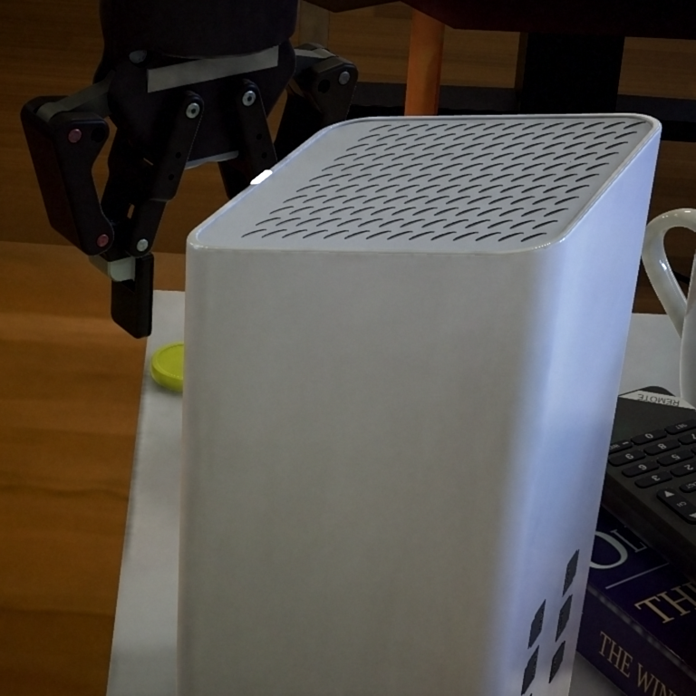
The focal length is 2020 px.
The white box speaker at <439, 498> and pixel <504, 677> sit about 63 mm from each other.
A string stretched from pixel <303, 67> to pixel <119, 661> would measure 258 mm.
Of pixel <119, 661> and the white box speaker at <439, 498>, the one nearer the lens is the white box speaker at <439, 498>.
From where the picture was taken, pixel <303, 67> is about 803 mm away.
